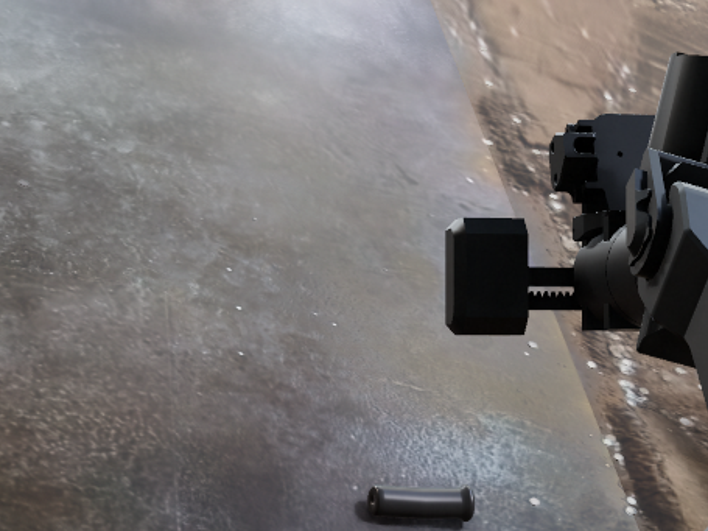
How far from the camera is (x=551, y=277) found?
0.999m

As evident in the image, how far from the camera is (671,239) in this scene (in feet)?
2.708

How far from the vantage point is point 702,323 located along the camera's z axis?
2.579 ft

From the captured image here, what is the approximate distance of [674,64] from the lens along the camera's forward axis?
3.006ft

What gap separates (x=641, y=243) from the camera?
83.7 cm

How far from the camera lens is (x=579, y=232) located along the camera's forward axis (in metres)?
0.988

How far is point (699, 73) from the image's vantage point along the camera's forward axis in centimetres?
90.2

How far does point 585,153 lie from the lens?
999 millimetres

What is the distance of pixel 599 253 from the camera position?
0.959 m
